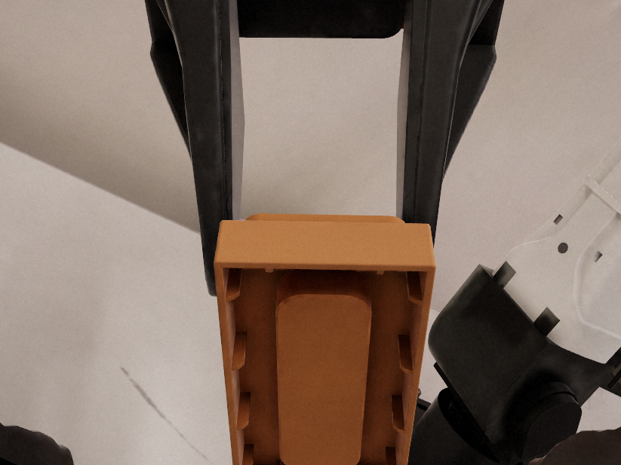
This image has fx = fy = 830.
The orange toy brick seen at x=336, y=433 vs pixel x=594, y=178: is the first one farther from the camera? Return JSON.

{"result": false}

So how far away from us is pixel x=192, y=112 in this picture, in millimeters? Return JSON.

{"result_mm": 145}

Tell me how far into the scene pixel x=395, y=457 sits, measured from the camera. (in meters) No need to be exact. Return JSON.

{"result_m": 0.16}

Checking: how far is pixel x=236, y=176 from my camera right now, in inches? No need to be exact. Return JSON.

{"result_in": 6}

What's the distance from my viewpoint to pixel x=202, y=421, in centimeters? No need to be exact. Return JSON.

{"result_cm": 49}

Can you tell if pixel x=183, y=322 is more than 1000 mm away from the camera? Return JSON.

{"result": false}

